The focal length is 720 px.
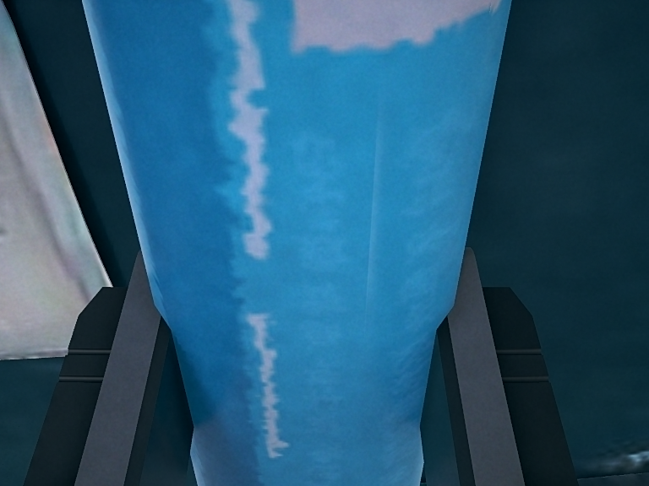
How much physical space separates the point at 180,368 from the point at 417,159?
0.04 m

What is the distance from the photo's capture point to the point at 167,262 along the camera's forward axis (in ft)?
0.25

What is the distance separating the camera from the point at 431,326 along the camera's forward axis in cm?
8.6

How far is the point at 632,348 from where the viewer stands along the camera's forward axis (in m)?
0.26

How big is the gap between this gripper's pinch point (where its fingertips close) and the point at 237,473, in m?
0.03

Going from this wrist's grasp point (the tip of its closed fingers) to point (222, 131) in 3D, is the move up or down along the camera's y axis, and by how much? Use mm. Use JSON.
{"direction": "up", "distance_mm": 21}

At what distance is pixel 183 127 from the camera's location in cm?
6.3

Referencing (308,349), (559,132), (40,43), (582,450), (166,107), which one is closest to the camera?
(166,107)

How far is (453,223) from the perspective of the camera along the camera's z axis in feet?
0.24

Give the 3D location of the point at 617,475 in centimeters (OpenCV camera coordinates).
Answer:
(12.8, 10.2, 31.7)

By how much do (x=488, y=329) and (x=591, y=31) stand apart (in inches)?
4.53

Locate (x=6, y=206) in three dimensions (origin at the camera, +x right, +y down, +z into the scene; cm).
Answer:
(-8.5, -1.0, 19.2)

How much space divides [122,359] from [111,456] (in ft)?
0.04

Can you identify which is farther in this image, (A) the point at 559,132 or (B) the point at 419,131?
(A) the point at 559,132

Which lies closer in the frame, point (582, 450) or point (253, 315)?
point (253, 315)

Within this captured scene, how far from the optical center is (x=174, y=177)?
67 millimetres

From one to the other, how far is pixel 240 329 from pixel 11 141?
0.13 metres

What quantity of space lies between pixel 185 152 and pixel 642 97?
6.21 inches

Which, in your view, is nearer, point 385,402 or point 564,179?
point 385,402

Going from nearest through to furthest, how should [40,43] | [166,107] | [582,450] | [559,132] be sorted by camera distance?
[166,107]
[40,43]
[559,132]
[582,450]

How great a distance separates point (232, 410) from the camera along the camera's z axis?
0.309 ft

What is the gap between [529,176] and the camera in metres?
0.20

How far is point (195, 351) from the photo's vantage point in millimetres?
87

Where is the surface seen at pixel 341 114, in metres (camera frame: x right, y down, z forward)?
(0.001, -0.011, 0.061)

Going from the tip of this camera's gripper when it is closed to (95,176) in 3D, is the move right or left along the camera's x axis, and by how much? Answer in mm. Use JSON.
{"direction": "left", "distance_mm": 61}

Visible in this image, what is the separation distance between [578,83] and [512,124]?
0.063 ft

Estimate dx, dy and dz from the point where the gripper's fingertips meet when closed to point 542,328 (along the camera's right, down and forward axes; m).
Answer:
(0.078, 0.018, 0.146)
